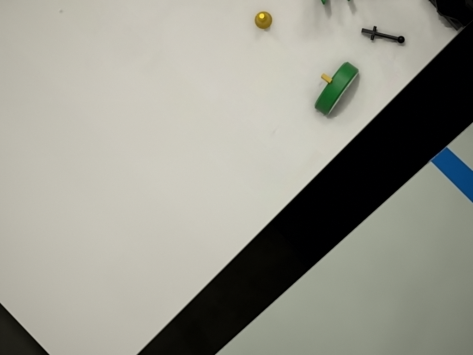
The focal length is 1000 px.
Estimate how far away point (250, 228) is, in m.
1.552
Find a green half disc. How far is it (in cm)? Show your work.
Pixel: (347, 75)
Endpoints: (315, 108), (348, 62)
Size in the image = √((348 - 315)² + (108 - 62)²) = 57 px
Actual size ≈ 8.7 cm
Depth = focal length · actual size / size in the image = 1000 · 8.7 / 57 = 152.6 cm
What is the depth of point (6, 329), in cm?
234.1
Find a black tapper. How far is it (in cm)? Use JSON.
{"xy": [398, 39], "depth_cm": 152.6}
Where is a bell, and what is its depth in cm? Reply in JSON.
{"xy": [260, 21], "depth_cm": 153.5}
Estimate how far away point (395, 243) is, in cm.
153.0
